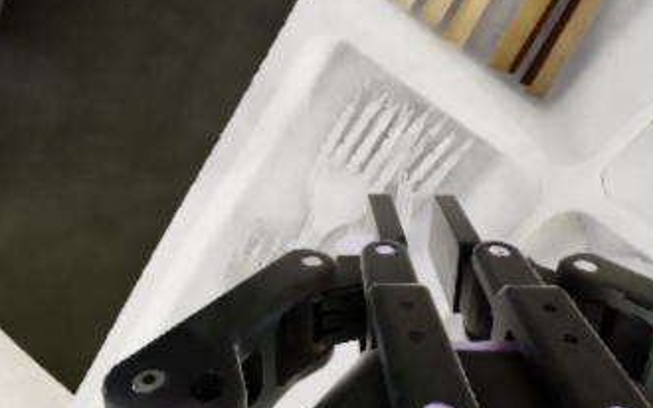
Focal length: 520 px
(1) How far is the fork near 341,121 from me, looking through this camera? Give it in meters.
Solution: Around 0.198 meters.
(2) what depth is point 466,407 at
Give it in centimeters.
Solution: Around 7.4 centimeters.
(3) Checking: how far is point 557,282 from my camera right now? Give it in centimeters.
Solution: Around 12.3 centimeters.
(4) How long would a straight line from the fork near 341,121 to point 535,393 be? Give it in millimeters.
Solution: Around 132 millimeters.
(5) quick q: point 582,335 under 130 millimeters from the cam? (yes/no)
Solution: Yes.
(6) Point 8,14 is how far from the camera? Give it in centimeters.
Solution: Around 22.0 centimeters.
